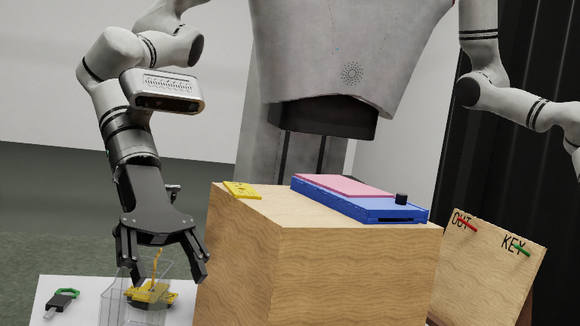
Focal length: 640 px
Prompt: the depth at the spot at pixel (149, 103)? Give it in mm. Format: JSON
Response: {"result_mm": 708}

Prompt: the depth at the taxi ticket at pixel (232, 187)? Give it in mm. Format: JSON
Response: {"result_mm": 847}

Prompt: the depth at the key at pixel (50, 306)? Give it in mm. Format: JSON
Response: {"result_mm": 900}

